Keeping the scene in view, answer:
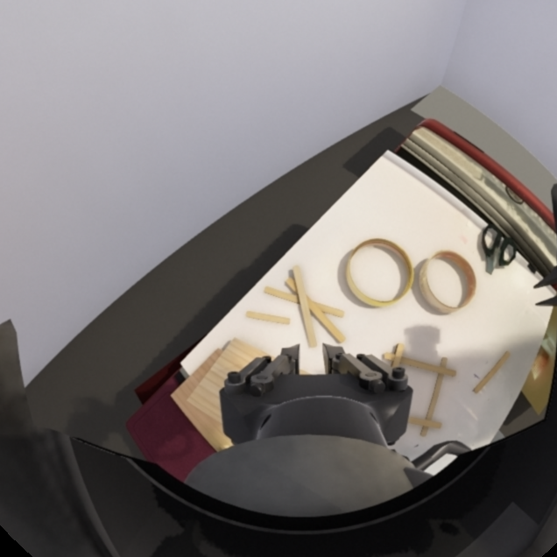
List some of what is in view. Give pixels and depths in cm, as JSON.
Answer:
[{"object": "beige tape roll", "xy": [469, 272], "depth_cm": 33.3}, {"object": "yellow tape roll", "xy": [407, 263], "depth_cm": 35.1}, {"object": "black scissors", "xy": [490, 257], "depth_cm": 34.8}, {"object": "tan popsicle stick", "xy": [304, 301], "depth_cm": 35.1}]

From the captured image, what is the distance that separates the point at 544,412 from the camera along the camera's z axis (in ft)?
2.441

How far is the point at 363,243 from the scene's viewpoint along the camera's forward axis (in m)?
0.360

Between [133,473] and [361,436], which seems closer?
[133,473]

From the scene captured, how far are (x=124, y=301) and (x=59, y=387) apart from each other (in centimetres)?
64.8

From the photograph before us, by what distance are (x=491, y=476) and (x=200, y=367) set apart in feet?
1.176

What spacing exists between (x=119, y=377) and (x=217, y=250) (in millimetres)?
752

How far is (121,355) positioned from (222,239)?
722 millimetres

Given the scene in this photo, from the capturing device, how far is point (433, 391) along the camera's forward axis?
29.5cm

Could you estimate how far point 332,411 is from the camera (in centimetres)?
7.9

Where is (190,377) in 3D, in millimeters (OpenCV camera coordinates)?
(-116, 132, 328)

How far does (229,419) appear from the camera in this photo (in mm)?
112

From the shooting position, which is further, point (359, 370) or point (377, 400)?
point (359, 370)

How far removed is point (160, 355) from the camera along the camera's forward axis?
3.435ft

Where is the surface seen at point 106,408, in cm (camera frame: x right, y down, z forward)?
(-79.5, 61.2, 97.1)

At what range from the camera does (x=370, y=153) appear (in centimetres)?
132.9

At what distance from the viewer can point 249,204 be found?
1.267 m

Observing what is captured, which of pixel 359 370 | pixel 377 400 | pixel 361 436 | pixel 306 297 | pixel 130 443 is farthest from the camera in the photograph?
pixel 130 443
